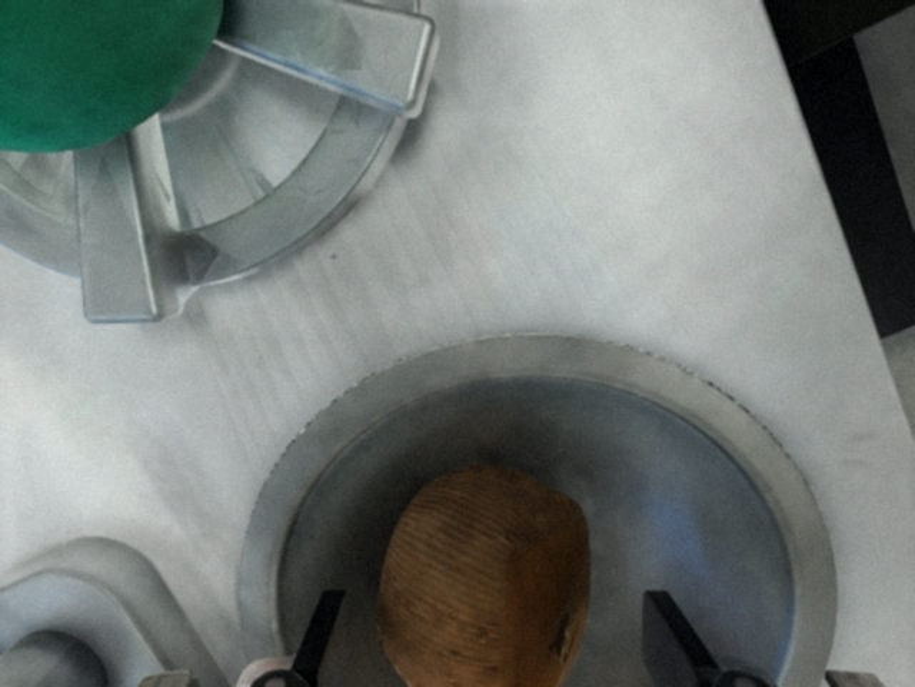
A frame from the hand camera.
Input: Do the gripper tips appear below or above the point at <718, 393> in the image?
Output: below
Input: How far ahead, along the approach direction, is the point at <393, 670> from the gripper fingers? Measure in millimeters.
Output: 17
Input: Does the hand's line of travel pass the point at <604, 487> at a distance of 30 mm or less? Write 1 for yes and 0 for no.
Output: 0
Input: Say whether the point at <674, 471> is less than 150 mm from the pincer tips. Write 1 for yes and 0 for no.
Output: 1
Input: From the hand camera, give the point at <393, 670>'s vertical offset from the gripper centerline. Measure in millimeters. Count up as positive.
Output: -38
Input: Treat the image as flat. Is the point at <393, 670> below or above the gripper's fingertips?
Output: below
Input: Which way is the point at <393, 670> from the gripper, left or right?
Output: left
